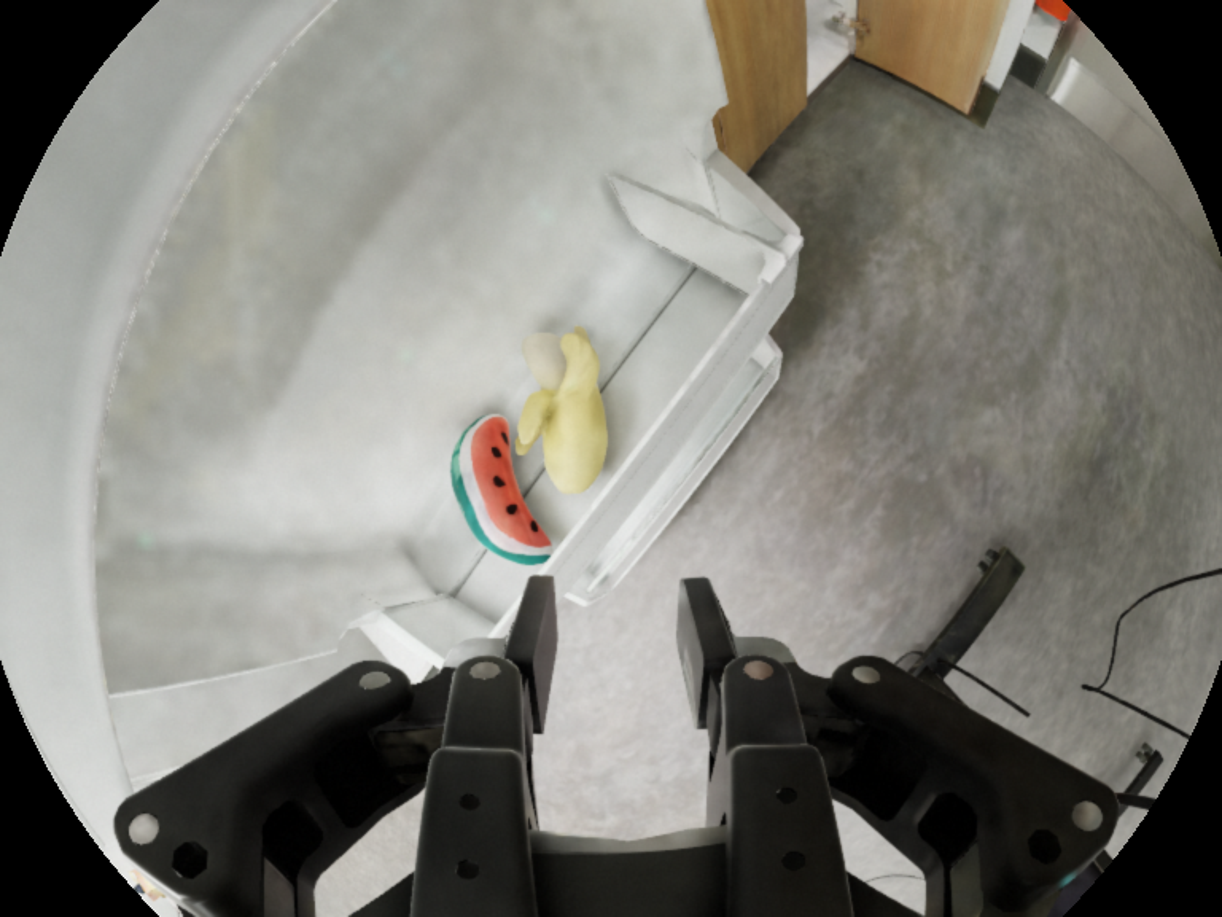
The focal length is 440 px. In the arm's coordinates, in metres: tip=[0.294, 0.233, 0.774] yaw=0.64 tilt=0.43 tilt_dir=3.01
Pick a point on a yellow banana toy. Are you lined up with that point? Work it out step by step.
Yellow banana toy: pixel (581, 438)
Where the gripper would land: (735, 514)
Offset right in the image ≈ -0.082 m
Offset up in the image ≈ 0.072 m
Image right, in the arm's axes = (cos(yaw), sin(yaw)) = (cos(0.64), sin(0.64)) = (0.802, 0.597)
Image up, in the arm's axes = (-sin(yaw), cos(yaw)) = (-0.597, 0.802)
Move = offset right × image right + offset up × image up = -0.082 × (0.802, 0.597) + 0.072 × (-0.597, 0.802) = (-0.109, 0.009) m
New position = tip + move = (0.294, 0.233) + (-0.109, 0.009) = (0.185, 0.242) m
Distance to move = √((-0.109)² + 0.009²) = 0.109 m
Lined up (within 0.02 m)? 0.109 ≥ 0.02, so no
